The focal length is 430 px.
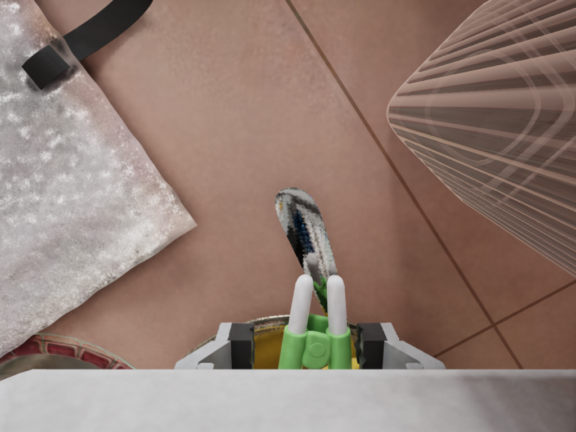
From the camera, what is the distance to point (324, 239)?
170mm

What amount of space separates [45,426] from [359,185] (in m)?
0.162

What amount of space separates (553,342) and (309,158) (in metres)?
0.167

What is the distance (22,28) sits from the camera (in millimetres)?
201

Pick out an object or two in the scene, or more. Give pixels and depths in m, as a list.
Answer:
- white training chopsticks (331, 334): 0.181 m

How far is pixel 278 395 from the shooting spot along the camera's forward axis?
0.409 feet

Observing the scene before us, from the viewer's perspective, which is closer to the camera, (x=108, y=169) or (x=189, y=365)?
(x=189, y=365)

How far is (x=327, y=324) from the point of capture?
186mm

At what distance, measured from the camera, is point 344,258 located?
230 mm

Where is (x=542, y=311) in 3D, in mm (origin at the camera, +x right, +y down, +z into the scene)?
(136, 51, 230)

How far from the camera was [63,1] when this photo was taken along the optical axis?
8.10 inches

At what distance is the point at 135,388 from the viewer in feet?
0.416

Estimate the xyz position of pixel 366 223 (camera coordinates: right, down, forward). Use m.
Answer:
(0.041, 0.004, 0.224)

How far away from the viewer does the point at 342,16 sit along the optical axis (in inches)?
7.86

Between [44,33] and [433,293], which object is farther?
[433,293]

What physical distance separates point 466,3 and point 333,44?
6.2 cm

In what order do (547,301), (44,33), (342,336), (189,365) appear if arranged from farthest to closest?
(547,301)
(44,33)
(342,336)
(189,365)

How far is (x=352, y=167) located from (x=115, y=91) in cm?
12.5
